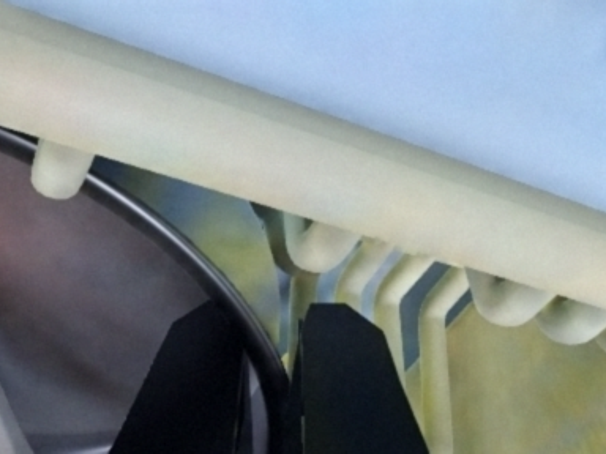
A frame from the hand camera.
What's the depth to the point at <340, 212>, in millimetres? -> 76 millimetres
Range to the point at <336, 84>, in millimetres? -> 74 millimetres
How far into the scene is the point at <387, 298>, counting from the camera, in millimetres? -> 150 millimetres
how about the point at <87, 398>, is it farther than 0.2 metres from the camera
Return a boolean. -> false
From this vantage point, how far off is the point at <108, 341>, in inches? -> 5.7 inches
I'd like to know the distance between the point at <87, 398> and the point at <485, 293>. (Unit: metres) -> 0.085 metres
